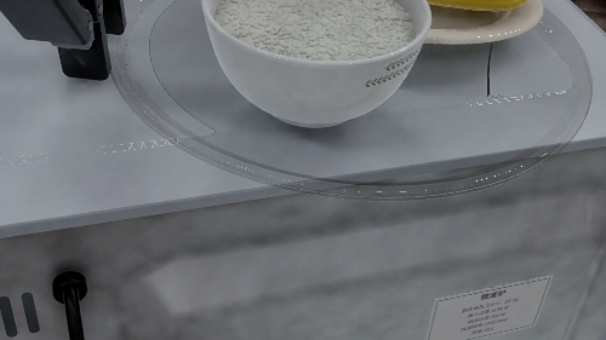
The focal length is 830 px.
distance between pixel (68,184) and the white bowl @ (319,87) (metres): 0.11
pixel (244,88) distance to camera (metres): 0.35
depth reading for the white bowl @ (319,87) (metres): 0.34
